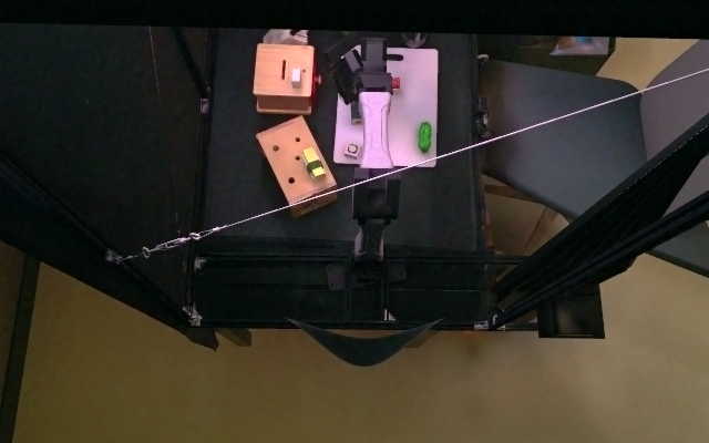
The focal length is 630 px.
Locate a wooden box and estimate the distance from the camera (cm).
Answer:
(277,58), 164.4 cm

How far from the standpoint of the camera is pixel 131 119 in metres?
1.12

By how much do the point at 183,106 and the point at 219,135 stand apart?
214 millimetres

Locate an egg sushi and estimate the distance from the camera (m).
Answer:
(319, 174), 1.498 m

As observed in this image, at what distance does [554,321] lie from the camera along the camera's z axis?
153.9 centimetres

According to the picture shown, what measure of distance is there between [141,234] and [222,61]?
2.447 feet

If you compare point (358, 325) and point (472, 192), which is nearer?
point (358, 325)

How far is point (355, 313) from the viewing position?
5.146ft

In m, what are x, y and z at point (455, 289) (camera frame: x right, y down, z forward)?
(0.258, 0.173, 1.591)

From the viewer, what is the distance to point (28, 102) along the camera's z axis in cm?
75.2

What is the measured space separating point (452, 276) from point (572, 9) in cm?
130.9

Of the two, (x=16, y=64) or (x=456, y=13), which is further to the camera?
(x=16, y=64)

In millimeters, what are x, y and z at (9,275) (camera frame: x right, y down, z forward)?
(-1185, 184, 2148)

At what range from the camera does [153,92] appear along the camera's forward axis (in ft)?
4.11

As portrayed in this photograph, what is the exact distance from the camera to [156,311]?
4.264 ft

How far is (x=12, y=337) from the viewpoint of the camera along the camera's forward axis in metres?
2.17

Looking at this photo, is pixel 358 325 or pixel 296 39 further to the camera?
pixel 296 39

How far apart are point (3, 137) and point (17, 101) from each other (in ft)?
0.17

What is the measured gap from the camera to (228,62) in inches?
69.40
